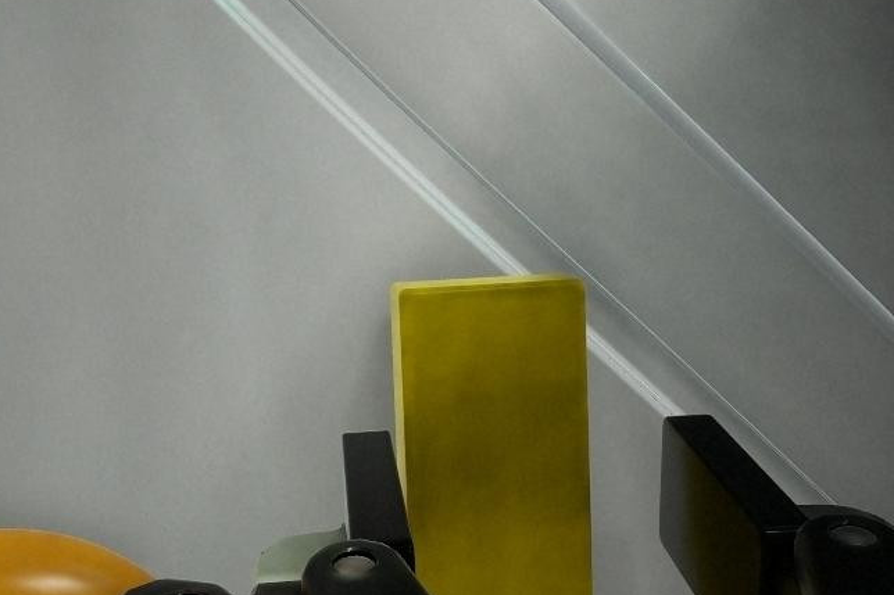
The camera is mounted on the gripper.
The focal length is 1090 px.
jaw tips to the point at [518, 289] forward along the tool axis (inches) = 0.3
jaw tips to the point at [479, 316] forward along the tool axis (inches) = 0.2
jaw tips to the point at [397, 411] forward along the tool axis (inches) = 0.4
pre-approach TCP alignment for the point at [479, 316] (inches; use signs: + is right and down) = (-0.2, -1.0)
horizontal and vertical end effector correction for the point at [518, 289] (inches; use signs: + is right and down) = (0.0, -1.2)
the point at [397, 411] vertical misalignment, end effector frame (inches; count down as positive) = -0.3
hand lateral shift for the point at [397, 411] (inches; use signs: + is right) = -0.7
